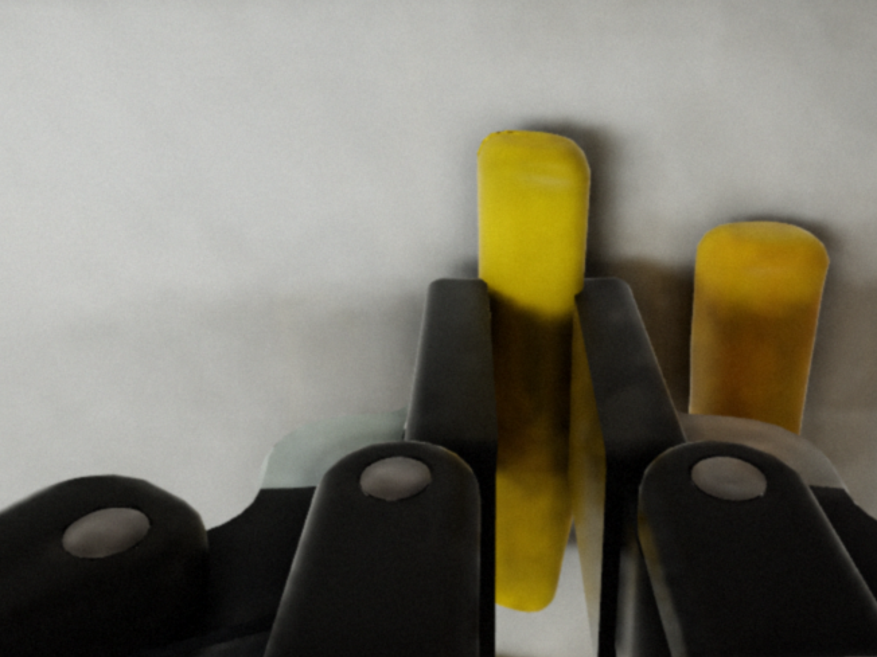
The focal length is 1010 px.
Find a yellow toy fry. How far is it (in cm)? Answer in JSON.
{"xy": [766, 323], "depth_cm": 11.0}
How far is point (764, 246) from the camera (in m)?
0.11
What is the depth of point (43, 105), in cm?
11.3
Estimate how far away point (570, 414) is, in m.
0.11
